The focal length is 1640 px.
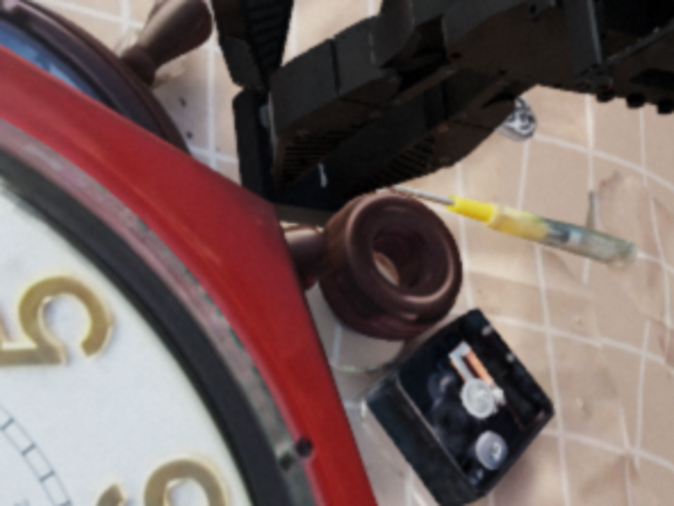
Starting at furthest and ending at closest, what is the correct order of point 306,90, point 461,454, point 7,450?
point 461,454, point 306,90, point 7,450

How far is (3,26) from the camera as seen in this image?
591 mm

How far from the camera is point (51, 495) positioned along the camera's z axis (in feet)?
1.640

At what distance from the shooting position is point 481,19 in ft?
1.674

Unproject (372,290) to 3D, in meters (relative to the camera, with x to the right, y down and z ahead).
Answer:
(0.013, 0.014, 0.624)

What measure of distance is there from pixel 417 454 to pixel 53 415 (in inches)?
7.21

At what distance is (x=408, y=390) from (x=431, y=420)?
1.5cm

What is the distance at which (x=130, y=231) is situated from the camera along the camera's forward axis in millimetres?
535

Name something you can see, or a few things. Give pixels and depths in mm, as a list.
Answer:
- opened black clock movement (463, 384): 675 mm
- yellow collared screwdriver (602, 254): 746 mm

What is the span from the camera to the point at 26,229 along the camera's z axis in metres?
0.523

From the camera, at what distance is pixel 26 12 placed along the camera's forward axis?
599mm

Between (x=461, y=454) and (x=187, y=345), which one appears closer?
(x=187, y=345)

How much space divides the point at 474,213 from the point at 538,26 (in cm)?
20.0

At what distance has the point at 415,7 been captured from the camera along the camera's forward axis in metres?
0.547

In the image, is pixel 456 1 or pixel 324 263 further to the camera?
pixel 324 263

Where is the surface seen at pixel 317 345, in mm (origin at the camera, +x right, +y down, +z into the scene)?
(-6, 31, 551)

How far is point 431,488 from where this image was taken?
2.126ft

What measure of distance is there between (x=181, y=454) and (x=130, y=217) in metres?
0.078
